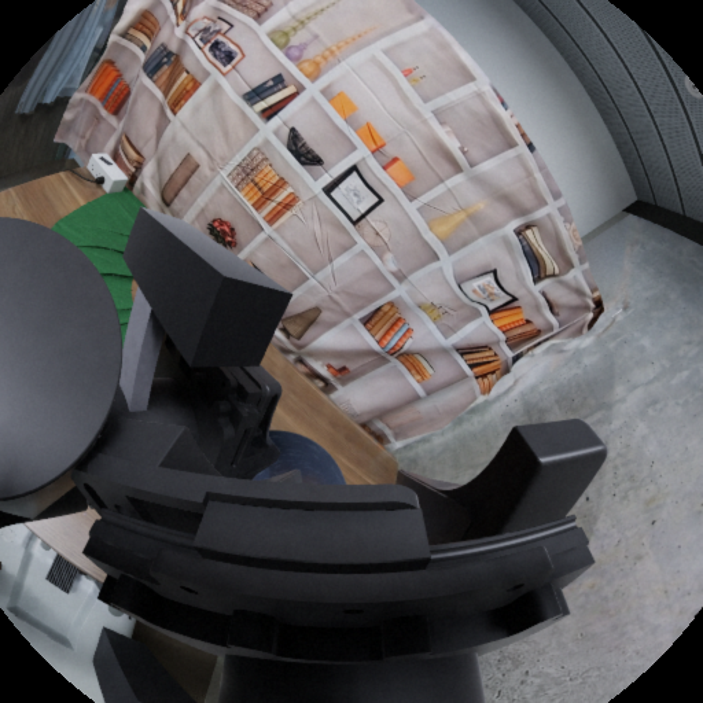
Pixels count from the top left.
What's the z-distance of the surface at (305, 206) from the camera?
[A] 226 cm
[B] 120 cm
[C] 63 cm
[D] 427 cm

[C]

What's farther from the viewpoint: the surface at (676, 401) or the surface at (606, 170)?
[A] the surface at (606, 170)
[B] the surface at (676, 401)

[A]

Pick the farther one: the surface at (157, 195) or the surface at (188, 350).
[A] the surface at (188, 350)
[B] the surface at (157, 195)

[B]

